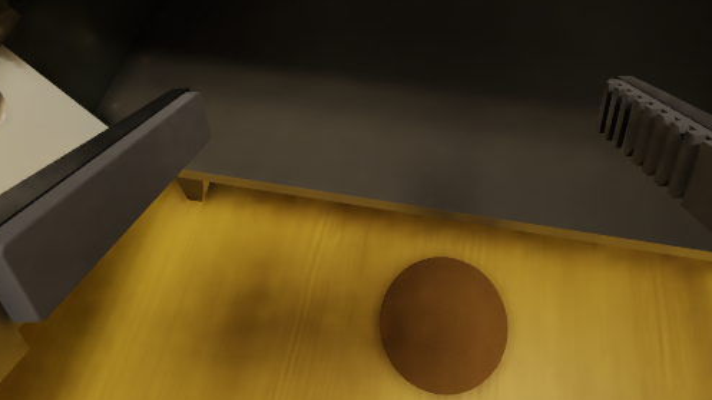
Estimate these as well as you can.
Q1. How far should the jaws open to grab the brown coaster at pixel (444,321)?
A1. Just about 9.6 cm.

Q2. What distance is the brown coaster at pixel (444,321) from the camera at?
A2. Maybe 31.0 cm.

